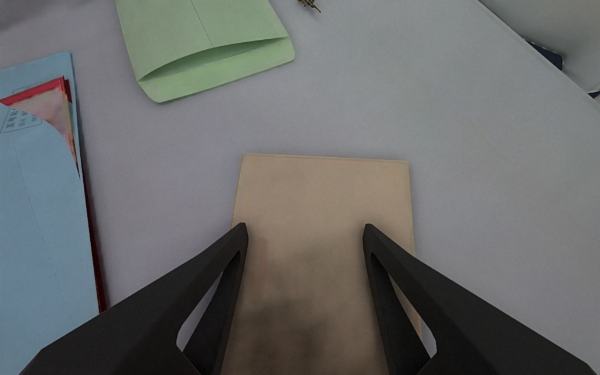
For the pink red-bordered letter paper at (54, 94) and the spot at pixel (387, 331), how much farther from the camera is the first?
5.8 centimeters
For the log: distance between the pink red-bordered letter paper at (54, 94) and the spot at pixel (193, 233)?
14.5 centimeters
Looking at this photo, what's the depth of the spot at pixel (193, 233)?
12.0 centimeters
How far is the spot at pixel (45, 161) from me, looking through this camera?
12.4 centimeters
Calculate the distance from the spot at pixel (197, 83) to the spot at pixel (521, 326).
19.3 centimeters
